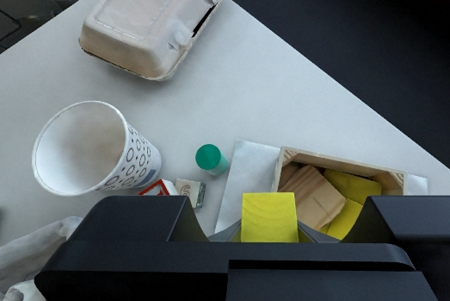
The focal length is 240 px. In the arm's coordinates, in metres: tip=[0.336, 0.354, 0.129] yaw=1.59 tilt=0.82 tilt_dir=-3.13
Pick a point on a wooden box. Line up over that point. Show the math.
Wooden box: at (287, 169)
Where the gripper would land: (264, 213)
Gap right in the image ≈ 0.030 m
Gap up in the image ≈ 0.052 m
Image right, in the arm's axes = (cos(yaw), sin(yaw)) = (cos(1.59), sin(1.59)) = (-0.019, 1.000)
Image up, in the arm's axes = (-sin(yaw), cos(yaw)) = (-1.000, -0.019)
Move = gap right × image right + gap up × image up = 0.030 × (-0.019, 1.000) + 0.052 × (-1.000, -0.019) = (-0.053, 0.029) m
Goal = tip + move = (0.336, 0.354) + (-0.053, 0.029) = (0.283, 0.383) m
Distance to move = √((-0.053)² + 0.029²) = 0.060 m
Lined up already (within 0.02 m)? 0.060 ≥ 0.02, so no
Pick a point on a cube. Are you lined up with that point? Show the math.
Cube: at (181, 184)
Where the gripper would land: (264, 213)
Gap right in the image ≈ -0.098 m
Gap up in the image ≈ 0.033 m
Image right, in the arm's axes = (cos(yaw), sin(yaw)) = (cos(1.59), sin(1.59)) = (-0.019, 1.000)
Image up, in the arm's axes = (-sin(yaw), cos(yaw)) = (-1.000, -0.019)
Move = gap right × image right + gap up × image up = -0.098 × (-0.019, 1.000) + 0.033 × (-1.000, -0.019) = (-0.031, -0.099) m
Goal = tip + move = (0.336, 0.354) + (-0.031, -0.099) = (0.305, 0.255) m
Distance to move = √((-0.031)² + (-0.099)²) = 0.104 m
Lined up (within 0.02 m)? 0.104 ≥ 0.02, so no
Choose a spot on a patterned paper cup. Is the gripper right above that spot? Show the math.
Patterned paper cup: at (84, 167)
Where the gripper would land: (264, 213)
Gap right in the image ≈ -0.201 m
Gap up in the image ≈ 0.050 m
Image right, in the arm's axes = (cos(yaw), sin(yaw)) = (cos(1.59), sin(1.59)) = (-0.019, 1.000)
Image up, in the arm's axes = (-sin(yaw), cos(yaw)) = (-1.000, -0.019)
Move = gap right × image right + gap up × image up = -0.201 × (-0.019, 1.000) + 0.050 × (-1.000, -0.019) = (-0.046, -0.202) m
Goal = tip + move = (0.336, 0.354) + (-0.046, -0.202) = (0.290, 0.152) m
Distance to move = √((-0.046)² + (-0.202)²) = 0.207 m
Lined up (within 0.02 m)? 0.207 ≥ 0.02, so no
